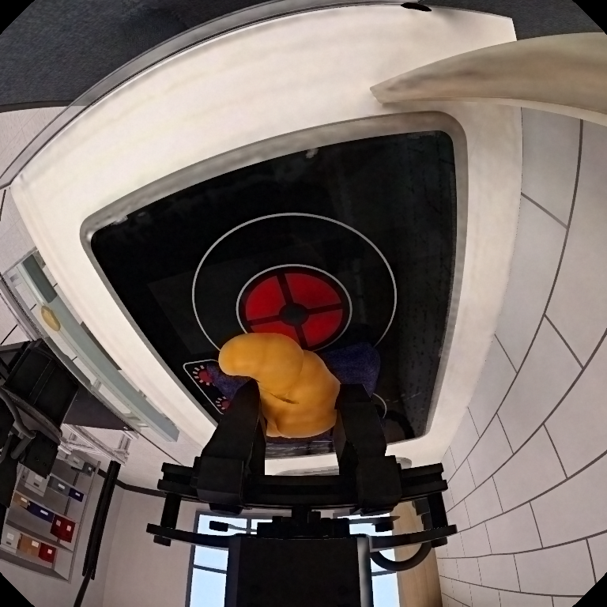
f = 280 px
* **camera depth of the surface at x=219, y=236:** 116 millimetres
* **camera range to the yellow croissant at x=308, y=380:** 91 millimetres
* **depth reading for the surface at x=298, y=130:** 92 millimetres
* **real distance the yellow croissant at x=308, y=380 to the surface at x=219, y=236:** 71 millimetres
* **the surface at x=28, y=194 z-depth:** 95 millimetres
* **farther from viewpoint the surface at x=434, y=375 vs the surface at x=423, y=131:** The surface at x=434, y=375
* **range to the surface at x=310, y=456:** 259 millimetres
